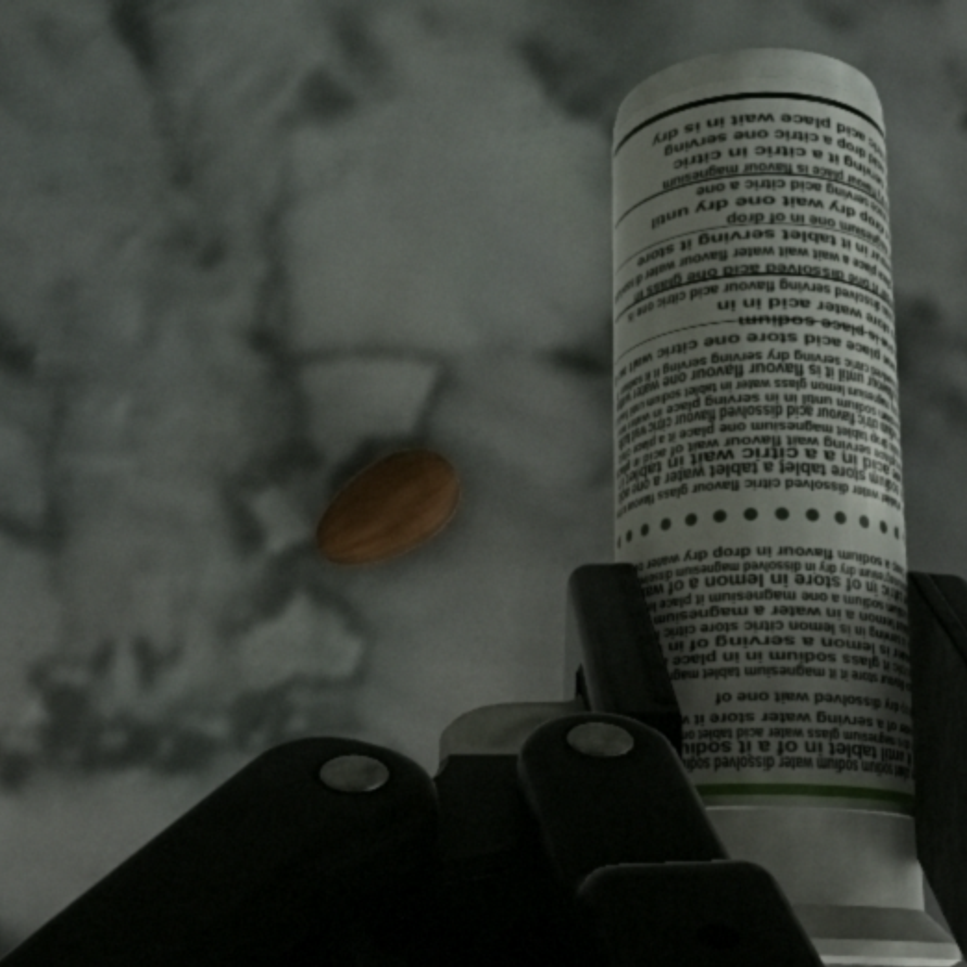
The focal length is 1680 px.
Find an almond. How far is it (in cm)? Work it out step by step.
Location: (402, 480)
Endpoints: (321, 553), (451, 467)
Span in the image = √((451 - 321)² + (553 - 467)²) = 156 px
Physical span ≈ 2.0 cm
Depth = focal length · physical span / span in the image = 1680 · 2.0 / 156 = 21.5 cm
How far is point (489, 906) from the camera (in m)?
0.119
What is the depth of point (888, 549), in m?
0.161
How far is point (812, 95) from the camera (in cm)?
16.9
